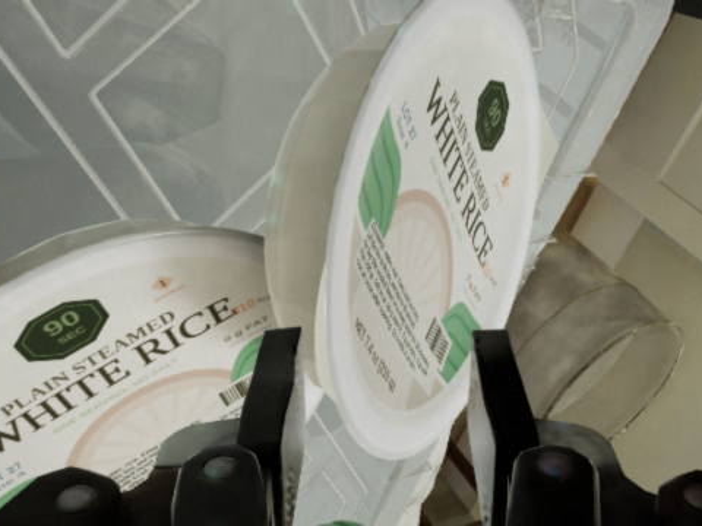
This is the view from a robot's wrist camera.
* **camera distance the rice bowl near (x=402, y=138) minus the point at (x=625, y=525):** 0.105 metres
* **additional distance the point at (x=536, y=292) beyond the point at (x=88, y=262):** 1.738 metres
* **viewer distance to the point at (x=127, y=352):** 0.246 metres
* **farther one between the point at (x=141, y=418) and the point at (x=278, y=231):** The point at (x=141, y=418)
